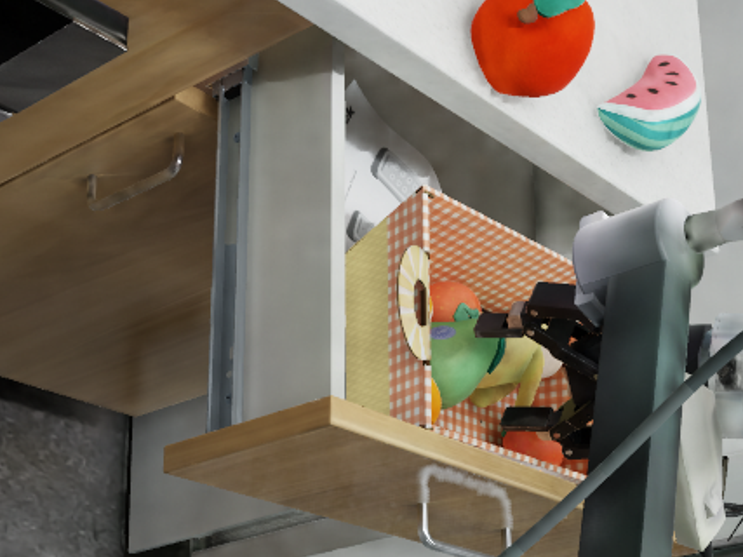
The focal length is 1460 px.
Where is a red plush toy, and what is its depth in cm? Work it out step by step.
Pixel: (522, 18)
Endpoints: (471, 40), (593, 40)
Size in the image = 593 - 471 = 122 px
Physical size: about 8.4 cm
Depth = focal length * physical size / size in the image = 1460 * 8.4 / 122 = 100.5 cm
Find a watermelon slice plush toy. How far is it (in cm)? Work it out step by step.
Pixel: (656, 122)
Endpoints: (635, 83), (680, 135)
Size in the image = sqrt((680 - 635)^2 + (135 - 83)^2) = 69 px
Physical size: about 5.7 cm
Depth = focal length * physical size / size in the image = 1460 * 5.7 / 69 = 120.6 cm
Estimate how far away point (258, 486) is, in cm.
99.6
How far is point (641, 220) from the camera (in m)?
0.488
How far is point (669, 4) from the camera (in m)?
1.302
